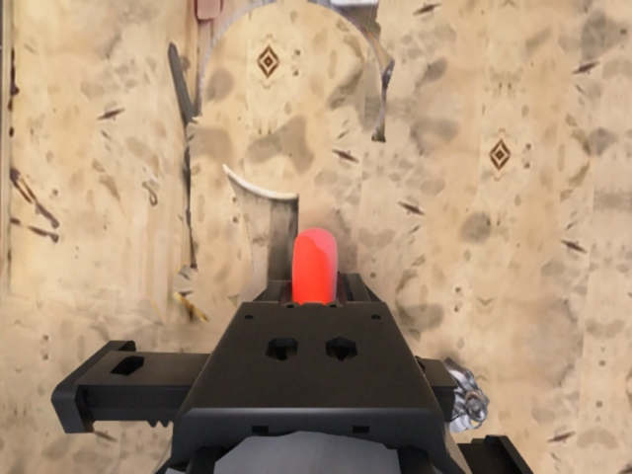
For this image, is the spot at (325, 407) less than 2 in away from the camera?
Yes.
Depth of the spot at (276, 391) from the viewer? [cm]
3.3 cm, roughly.
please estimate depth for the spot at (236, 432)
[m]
Looks like 0.031 m.
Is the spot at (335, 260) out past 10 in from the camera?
No.
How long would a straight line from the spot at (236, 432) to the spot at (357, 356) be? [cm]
Around 2.0 cm, point to point.
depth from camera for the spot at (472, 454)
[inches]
I'd say 2.4 in.
